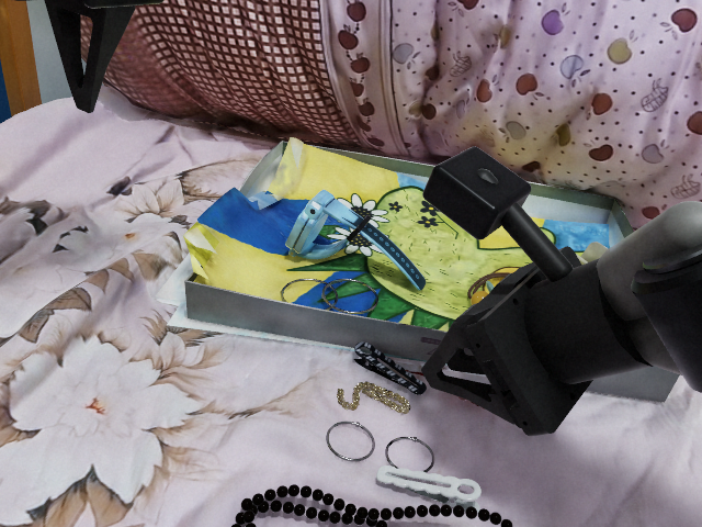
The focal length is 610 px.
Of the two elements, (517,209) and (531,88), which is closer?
(517,209)

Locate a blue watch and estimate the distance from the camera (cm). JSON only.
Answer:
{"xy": [315, 217], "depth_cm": 50.2}

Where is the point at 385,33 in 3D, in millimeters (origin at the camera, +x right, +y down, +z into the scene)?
(33, -217, 571)

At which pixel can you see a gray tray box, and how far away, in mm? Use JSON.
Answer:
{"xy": [426, 342], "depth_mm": 429}

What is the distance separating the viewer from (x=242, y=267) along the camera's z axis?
493mm

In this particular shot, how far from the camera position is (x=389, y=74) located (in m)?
0.599

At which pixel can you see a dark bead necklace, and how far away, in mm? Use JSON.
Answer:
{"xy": [335, 518], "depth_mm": 315}

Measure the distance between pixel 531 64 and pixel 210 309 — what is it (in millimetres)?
357

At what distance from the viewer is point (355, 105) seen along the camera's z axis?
64.1cm

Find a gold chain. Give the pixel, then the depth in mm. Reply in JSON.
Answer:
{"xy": [403, 401], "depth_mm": 408}

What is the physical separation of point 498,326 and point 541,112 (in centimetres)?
33.2

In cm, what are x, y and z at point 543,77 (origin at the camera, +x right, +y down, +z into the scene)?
(17.4, -16.8, 54.1)

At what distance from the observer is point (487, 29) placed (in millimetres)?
553

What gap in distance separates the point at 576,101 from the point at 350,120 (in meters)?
0.239

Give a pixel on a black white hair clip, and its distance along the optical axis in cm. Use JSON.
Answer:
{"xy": [373, 362], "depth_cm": 42.7}

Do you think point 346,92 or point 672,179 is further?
point 346,92

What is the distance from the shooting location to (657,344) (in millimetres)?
261

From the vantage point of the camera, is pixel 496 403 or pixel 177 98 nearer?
pixel 496 403

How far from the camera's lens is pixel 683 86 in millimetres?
510

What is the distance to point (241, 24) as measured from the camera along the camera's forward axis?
0.606 m

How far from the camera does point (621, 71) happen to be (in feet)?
1.691

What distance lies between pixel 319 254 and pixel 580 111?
27.3 centimetres
